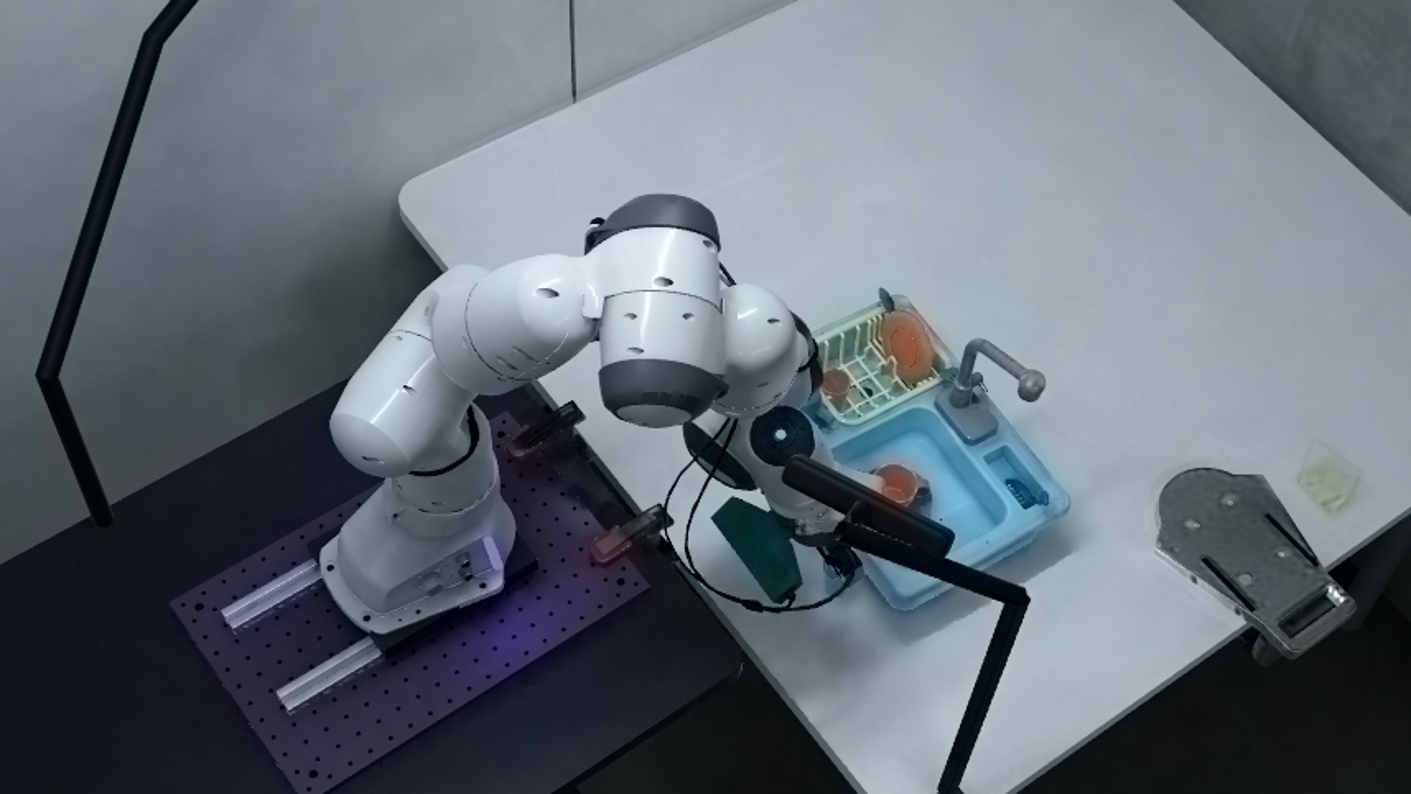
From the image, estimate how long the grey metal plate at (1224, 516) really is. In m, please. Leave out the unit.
0.28

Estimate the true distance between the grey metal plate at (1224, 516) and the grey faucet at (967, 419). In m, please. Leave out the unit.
0.36

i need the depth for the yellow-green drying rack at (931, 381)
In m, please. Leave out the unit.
2.58

